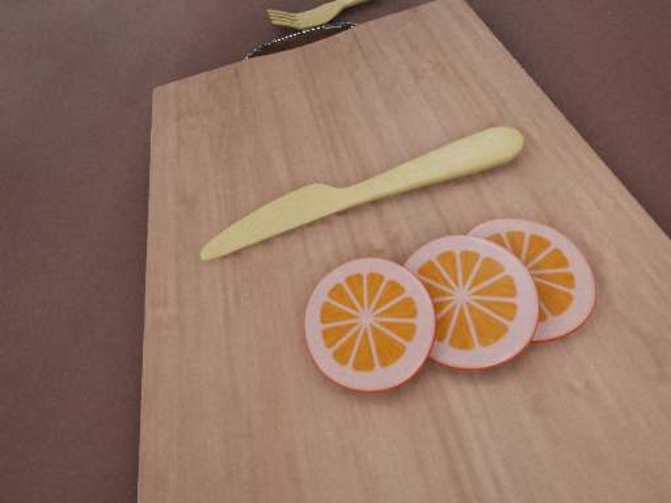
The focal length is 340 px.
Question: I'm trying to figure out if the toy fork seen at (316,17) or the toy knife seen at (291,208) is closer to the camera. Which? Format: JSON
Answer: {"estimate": "toy knife"}

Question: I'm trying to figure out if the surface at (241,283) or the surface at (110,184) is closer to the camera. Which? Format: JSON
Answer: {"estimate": "surface at (241,283)"}

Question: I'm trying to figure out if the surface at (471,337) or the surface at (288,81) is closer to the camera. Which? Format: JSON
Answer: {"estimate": "surface at (471,337)"}

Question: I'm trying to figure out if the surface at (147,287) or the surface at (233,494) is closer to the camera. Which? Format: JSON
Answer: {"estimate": "surface at (233,494)"}

